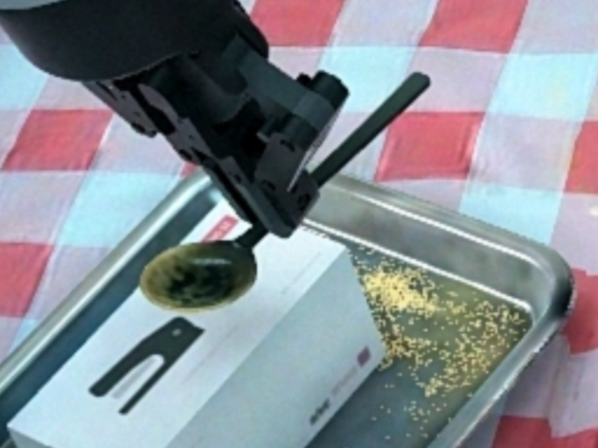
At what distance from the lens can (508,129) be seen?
117.7 cm

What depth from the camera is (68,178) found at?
1.217 meters

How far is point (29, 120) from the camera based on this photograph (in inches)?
49.28

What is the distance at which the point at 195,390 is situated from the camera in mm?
1034

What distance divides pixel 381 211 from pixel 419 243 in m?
0.020

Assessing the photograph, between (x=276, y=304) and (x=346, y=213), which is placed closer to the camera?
(x=276, y=304)

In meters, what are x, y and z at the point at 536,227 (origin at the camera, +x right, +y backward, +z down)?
(0.090, -1.142, 0.001)

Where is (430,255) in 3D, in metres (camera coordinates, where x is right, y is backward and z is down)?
(0.050, -1.132, 0.012)

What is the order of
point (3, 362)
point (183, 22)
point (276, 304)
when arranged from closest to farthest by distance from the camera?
point (183, 22) → point (276, 304) → point (3, 362)

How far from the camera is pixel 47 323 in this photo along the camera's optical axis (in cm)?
113.3

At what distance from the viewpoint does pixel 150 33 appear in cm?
87.4

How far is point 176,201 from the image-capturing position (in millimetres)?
1168

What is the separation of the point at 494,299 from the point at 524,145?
82 millimetres

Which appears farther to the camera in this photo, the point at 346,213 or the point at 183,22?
the point at 346,213

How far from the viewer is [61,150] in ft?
4.039

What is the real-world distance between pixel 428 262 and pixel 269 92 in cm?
24.5

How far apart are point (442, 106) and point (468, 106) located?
1.1 centimetres
